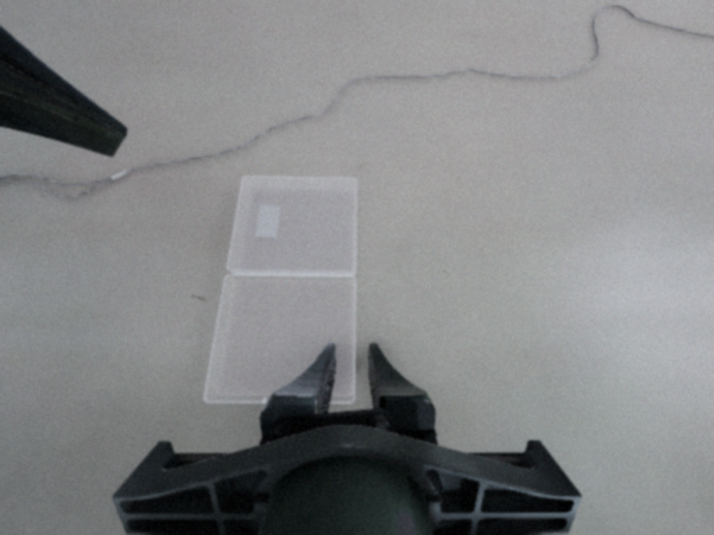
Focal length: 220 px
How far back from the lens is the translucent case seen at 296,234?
20.3 cm.
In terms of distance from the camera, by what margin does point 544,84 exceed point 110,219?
5.5 cm.
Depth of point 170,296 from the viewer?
18.8 cm.
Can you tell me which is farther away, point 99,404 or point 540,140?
Point 540,140.
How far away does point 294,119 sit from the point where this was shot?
24.2 cm.
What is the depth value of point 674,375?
17.7 cm.
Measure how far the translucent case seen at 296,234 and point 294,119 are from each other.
14.0 cm.
